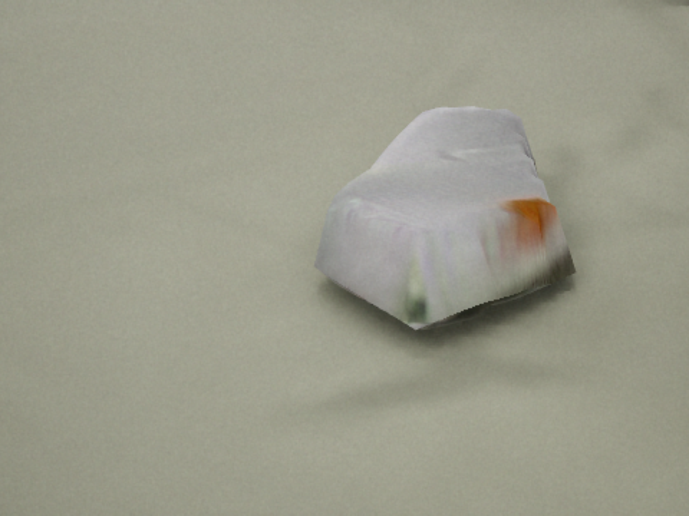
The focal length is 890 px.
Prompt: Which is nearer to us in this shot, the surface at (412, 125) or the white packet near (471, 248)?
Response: the white packet near (471, 248)

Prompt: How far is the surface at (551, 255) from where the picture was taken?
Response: 21.3 cm

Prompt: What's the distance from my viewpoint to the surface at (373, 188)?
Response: 22.0 cm

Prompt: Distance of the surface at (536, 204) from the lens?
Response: 21.1 cm

